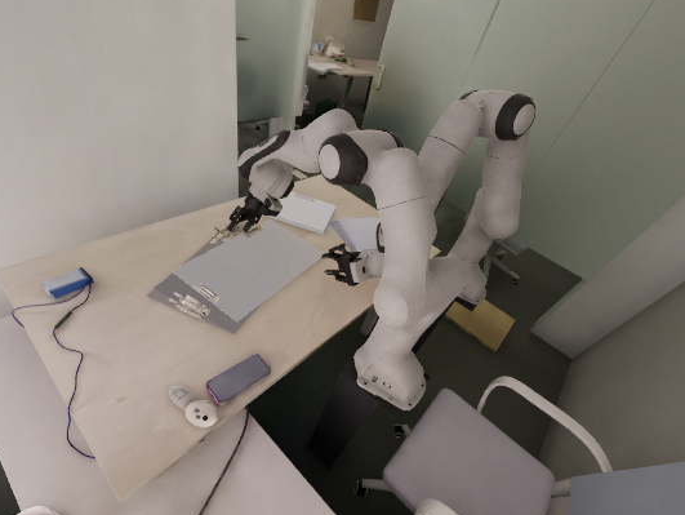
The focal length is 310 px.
Pick the farther one: the surface at <548, 492> or the phone at <222, 387>.
A. the phone at <222, 387> B. the surface at <548, 492>
B
Depth reading at the grey open folder at <178, 287>?
A. 96 cm B. 61 cm
A
how far is the surface at <329, 272> from the grey open folder at <178, 287> in real life
A. 82 cm B. 50 cm C. 133 cm
B
